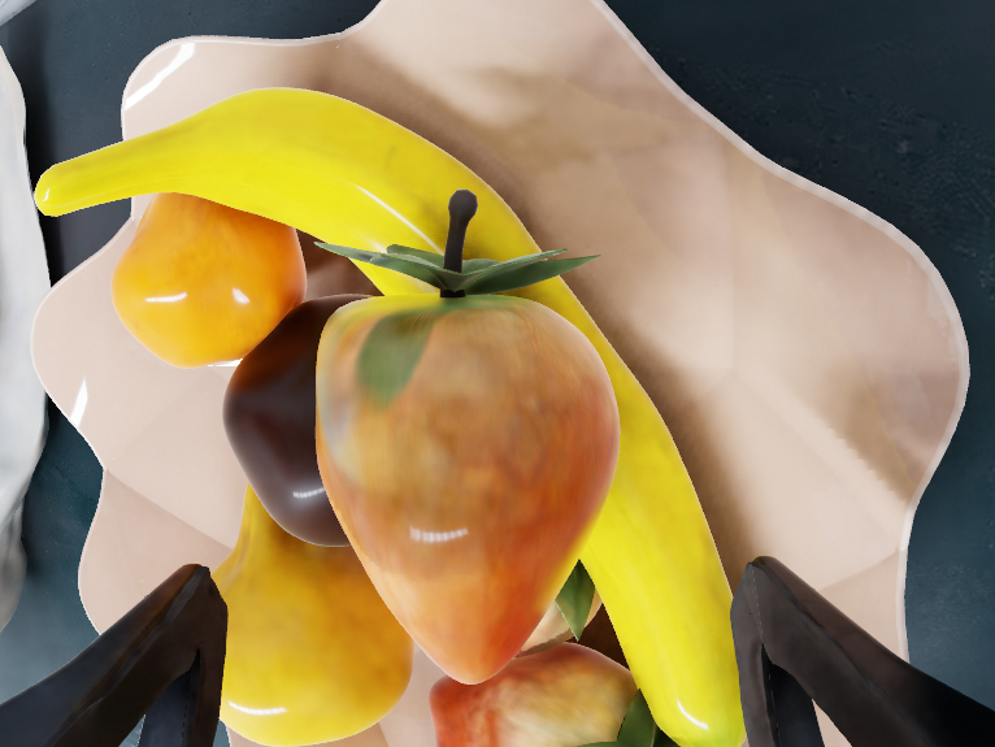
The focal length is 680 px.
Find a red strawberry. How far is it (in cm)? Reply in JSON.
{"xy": [517, 473], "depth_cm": 9.1}
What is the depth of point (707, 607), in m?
0.124
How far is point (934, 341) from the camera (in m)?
0.089
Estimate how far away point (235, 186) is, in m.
0.131
